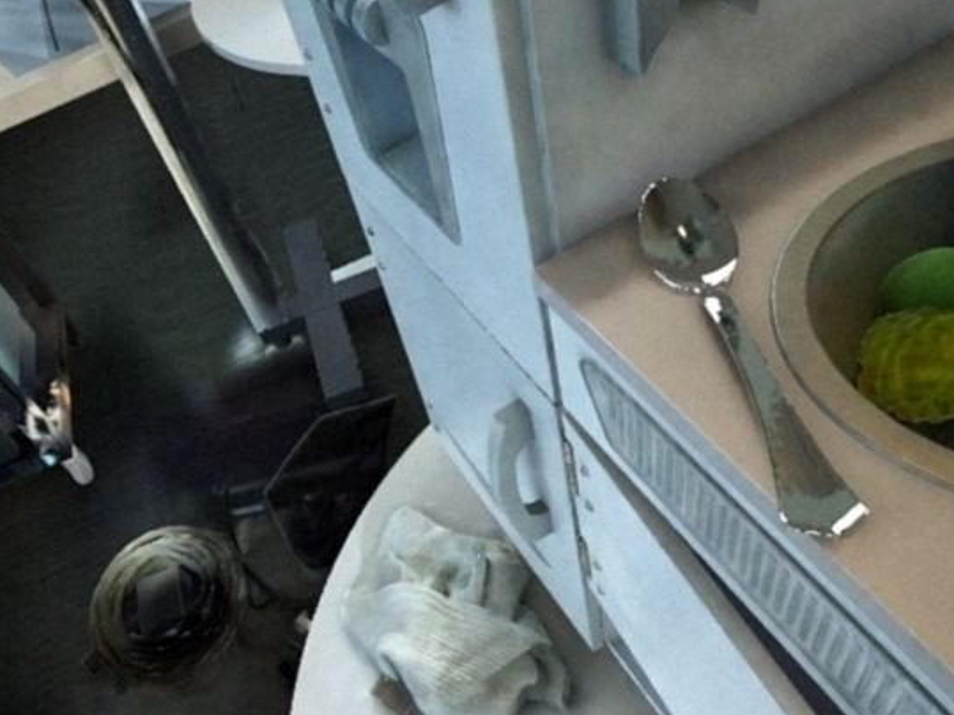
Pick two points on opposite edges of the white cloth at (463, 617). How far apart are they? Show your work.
True size ≈ 15.0 cm
Endpoints: (364, 657), (523, 593)
Apparent size = sqrt((523 - 364)^2 + (657 - 593)^2) = 171 px
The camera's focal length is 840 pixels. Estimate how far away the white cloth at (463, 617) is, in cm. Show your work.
Depth = focal length * true size / apparent size = 840 * 15.0 / 171 = 73.7 cm
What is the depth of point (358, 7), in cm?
33.6
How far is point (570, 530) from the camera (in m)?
0.498
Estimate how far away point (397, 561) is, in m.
0.758
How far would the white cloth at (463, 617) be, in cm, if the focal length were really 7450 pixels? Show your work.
Depth = focal length * true size / apparent size = 7450 * 15.0 / 171 = 653.5 cm
